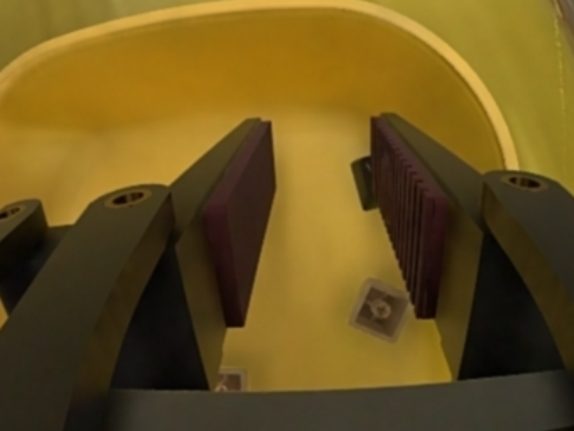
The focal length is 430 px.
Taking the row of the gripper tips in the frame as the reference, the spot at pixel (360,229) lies below it.
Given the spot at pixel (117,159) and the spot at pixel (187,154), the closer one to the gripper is the spot at pixel (187,154).
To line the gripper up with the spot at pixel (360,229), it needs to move 1.3 cm to the right.
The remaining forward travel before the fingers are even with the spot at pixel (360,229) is 1.4 cm.
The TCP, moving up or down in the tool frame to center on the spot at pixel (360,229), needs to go 3.0 cm down.
